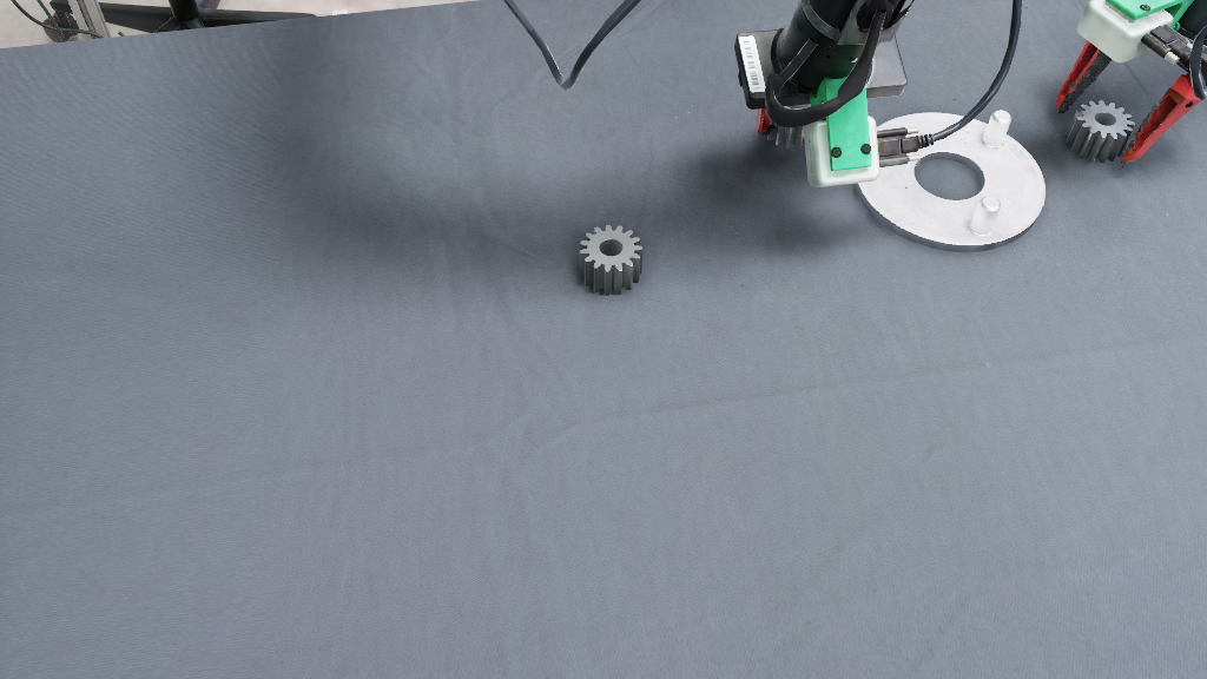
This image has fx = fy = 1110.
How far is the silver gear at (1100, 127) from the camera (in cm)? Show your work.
Physical span ~ 4.5 cm
Endpoints: (1086, 156), (1113, 102)
Span in pixels = sqrt((1113 - 1086)**2 + (156 - 102)**2) = 60 px
Distance = focal length * physical span / span in pixels = 1110 * 4.5 / 60 = 83.2 cm
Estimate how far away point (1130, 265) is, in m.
0.770
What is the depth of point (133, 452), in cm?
67.2
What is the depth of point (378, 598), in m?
0.615
